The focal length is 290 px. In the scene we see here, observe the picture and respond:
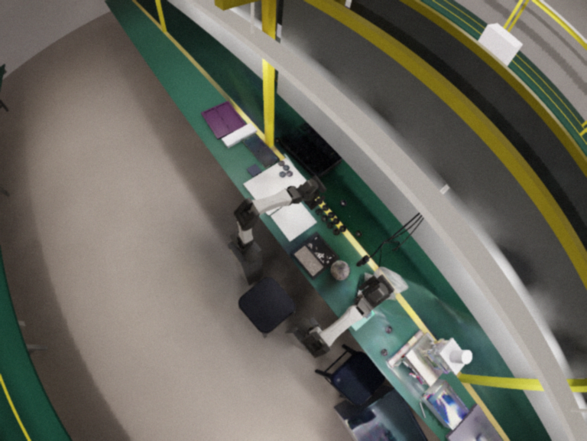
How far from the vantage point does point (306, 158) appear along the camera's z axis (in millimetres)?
1771

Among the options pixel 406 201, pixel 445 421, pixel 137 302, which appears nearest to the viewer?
pixel 406 201

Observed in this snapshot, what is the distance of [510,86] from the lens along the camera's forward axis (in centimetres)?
78.3

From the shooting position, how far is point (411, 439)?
150.0 centimetres

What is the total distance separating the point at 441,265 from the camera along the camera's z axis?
1106mm

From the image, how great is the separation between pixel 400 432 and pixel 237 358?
4.443 feet

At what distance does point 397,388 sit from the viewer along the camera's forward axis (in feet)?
4.404

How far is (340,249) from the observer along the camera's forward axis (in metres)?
1.633

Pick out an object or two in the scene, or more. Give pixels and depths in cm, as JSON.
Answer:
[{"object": "black parts tray", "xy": [319, 243], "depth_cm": 163.2}, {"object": "black chair", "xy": [363, 380], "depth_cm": 161.6}, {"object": "white sheet", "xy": [292, 213], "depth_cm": 168.7}, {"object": "dark tray", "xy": [259, 146], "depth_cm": 185.1}, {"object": "stool", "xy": [265, 311], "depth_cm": 174.3}, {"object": "white machine", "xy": [449, 357], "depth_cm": 112.9}]

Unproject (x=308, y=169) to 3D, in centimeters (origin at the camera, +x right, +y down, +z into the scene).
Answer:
(9.5, -32.3, 179.3)

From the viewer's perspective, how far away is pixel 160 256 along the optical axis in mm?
2252

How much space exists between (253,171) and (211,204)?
2.859 feet

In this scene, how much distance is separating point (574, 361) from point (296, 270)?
2009 mm

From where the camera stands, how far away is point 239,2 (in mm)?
815

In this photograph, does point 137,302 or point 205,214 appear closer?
point 137,302

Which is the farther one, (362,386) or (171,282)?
(171,282)

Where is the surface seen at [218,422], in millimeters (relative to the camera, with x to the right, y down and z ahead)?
(-580, 1567, 1786)

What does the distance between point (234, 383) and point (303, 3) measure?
93.79 inches
